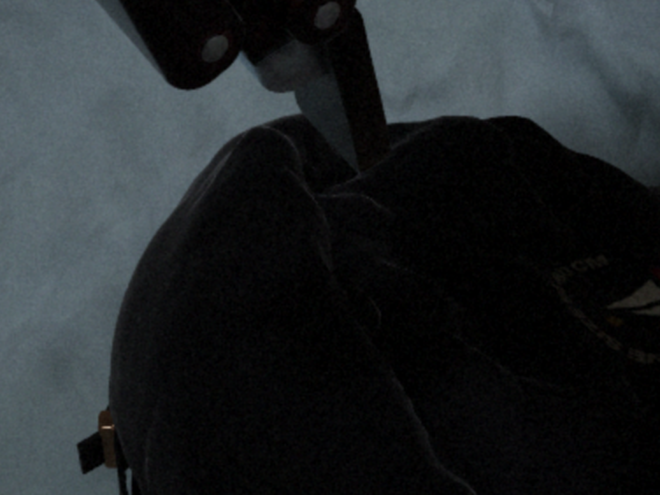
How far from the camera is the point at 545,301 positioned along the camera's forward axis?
36.3 centimetres

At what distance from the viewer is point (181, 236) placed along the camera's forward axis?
1.169 ft

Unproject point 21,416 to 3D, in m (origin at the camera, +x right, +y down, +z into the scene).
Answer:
(-0.101, 0.056, 0.472)

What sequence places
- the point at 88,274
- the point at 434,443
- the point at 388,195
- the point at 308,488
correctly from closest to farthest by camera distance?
1. the point at 308,488
2. the point at 434,443
3. the point at 388,195
4. the point at 88,274

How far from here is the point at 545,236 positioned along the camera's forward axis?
393 mm

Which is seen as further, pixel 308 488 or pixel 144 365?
pixel 144 365

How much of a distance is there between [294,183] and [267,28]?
0.123m

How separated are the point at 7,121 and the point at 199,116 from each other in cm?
7.3

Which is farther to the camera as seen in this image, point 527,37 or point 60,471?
point 527,37

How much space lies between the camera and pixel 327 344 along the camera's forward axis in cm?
30.7

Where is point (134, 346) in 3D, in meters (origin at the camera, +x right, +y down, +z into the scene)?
(-0.048, 0.024, 0.352)

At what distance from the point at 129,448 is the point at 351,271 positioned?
2.75 inches

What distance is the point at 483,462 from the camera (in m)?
0.317

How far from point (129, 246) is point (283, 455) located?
232 millimetres

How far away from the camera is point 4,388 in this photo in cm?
47.6

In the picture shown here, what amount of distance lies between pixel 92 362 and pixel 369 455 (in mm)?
210

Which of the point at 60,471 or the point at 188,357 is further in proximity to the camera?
the point at 60,471

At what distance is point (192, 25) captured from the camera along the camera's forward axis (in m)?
0.202

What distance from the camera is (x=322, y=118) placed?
10.00 inches

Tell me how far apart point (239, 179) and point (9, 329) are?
6.89 inches

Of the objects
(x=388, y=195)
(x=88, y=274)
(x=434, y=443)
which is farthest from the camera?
(x=88, y=274)

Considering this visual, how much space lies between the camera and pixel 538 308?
0.362 m

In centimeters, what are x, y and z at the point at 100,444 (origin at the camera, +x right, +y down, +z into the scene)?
(-6.4, 5.5, 40.2)
